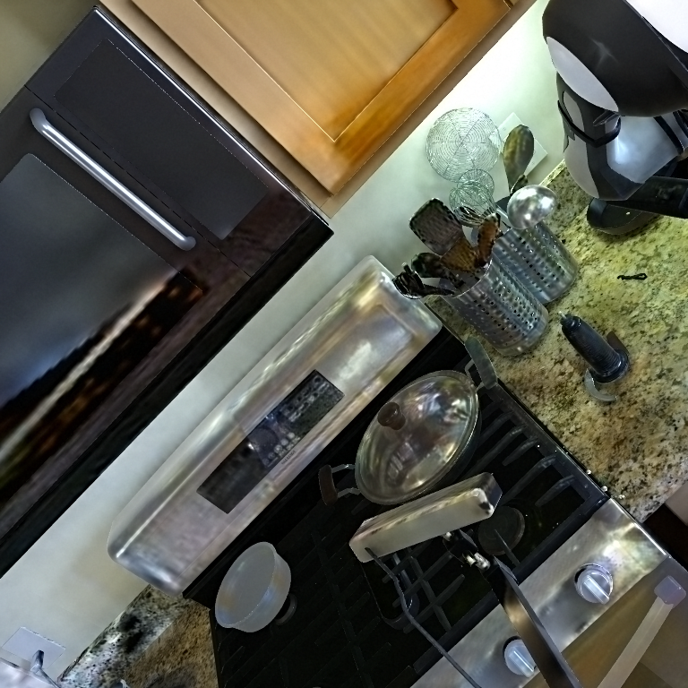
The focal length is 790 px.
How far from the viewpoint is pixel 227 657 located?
150.8cm

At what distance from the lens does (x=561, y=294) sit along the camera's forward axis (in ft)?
4.867

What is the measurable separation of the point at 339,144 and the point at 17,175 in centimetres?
43.0

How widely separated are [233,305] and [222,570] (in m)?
0.719

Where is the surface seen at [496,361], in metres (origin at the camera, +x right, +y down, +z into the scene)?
(0.289, 0.033, 1.506)

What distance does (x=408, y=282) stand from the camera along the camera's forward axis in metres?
1.370

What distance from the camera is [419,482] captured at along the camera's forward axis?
1276 millimetres

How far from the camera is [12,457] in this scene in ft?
3.654

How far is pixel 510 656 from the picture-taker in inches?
41.18

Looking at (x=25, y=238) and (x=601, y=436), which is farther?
(x=601, y=436)

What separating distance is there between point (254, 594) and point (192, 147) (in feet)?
2.948

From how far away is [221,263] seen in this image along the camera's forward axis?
1.081 m

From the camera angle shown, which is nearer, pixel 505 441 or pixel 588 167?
pixel 588 167

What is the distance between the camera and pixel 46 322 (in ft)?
3.451

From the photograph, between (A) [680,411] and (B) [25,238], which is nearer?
(B) [25,238]

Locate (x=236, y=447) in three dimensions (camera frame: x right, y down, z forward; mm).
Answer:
(-199, 192, 1476)

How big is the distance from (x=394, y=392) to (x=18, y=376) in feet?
2.337
